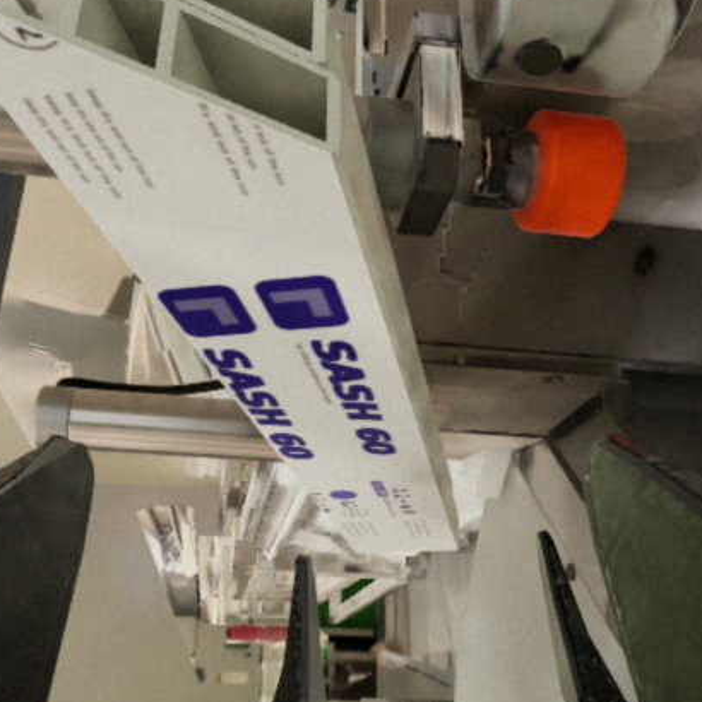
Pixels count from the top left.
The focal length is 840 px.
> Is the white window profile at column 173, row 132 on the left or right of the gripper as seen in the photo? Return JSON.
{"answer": "left"}
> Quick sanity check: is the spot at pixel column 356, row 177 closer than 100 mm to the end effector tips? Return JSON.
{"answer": true}
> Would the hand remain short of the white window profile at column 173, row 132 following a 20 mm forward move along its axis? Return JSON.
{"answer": true}
